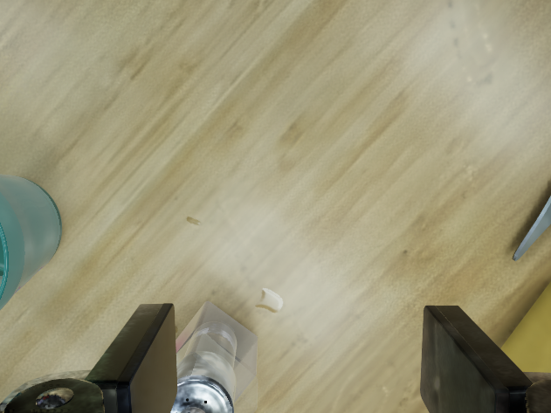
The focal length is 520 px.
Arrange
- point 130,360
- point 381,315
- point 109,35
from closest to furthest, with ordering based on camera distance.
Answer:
point 130,360
point 109,35
point 381,315

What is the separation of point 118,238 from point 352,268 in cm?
13.1

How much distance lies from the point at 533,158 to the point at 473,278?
0.242 ft

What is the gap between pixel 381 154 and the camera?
0.29m

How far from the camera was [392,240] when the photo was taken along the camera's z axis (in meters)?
0.29

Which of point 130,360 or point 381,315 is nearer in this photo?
point 130,360

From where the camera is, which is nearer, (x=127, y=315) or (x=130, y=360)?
(x=130, y=360)

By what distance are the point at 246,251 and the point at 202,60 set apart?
0.11 m

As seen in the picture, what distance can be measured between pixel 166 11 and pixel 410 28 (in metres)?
0.13

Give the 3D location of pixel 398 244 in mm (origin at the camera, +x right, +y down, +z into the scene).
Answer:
(69, 22, 292)

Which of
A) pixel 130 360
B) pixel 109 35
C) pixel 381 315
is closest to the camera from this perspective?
pixel 130 360

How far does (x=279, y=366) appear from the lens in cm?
29.9

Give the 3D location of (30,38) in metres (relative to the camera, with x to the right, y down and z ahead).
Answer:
(-0.130, -0.089, 0.276)

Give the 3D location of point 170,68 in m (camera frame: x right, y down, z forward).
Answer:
(-0.056, -0.074, 0.279)

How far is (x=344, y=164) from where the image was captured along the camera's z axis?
0.29 m

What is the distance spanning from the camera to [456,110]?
0.932 ft

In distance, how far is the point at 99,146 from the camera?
0.28 metres

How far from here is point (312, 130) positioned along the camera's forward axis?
284 millimetres

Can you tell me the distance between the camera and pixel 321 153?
0.28 meters

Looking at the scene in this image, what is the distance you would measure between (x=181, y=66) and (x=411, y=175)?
0.455 ft

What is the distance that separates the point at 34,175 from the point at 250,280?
13.1 centimetres

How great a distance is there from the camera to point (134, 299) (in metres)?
0.29
